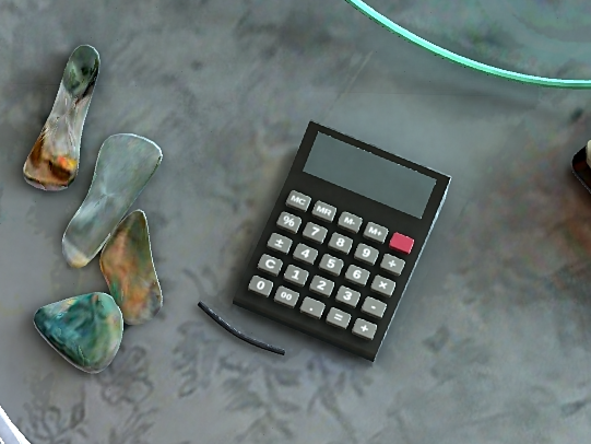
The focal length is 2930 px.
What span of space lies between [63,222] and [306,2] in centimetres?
25.7

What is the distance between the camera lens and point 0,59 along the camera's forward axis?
2.212 metres

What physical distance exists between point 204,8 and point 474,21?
0.206 metres

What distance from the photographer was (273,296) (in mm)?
2138

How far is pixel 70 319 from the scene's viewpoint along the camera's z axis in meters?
2.122

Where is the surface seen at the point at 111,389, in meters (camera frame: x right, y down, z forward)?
(-0.133, 0.121, 2.118)

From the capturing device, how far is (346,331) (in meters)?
2.131

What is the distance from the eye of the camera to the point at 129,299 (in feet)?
7.019

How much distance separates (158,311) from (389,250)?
17.4cm

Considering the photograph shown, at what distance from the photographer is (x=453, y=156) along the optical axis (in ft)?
7.215

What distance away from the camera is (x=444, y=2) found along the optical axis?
88.46 inches

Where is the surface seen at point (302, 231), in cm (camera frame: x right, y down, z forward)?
(0.5, 0.7, 215.2)

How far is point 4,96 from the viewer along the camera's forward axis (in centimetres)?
220.1

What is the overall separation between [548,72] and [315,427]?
0.336 m

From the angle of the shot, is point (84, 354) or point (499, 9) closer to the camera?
point (84, 354)

